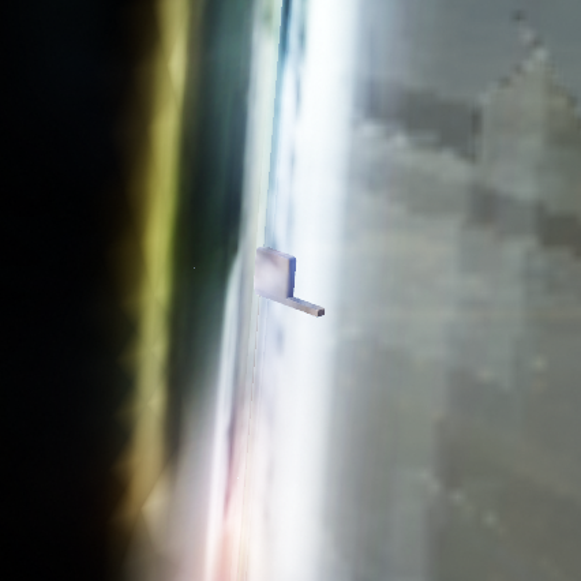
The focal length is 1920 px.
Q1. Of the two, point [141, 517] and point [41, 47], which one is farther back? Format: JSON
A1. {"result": "point [141, 517]"}

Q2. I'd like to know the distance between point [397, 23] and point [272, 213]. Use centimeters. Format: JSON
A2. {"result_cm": 12.4}

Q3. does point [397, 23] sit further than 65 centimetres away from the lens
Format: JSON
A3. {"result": true}

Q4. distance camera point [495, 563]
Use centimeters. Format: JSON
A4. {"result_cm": 87.9}

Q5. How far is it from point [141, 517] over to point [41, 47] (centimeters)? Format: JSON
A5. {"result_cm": 24.9}

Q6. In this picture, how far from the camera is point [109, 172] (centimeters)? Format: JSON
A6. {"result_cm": 84.1}

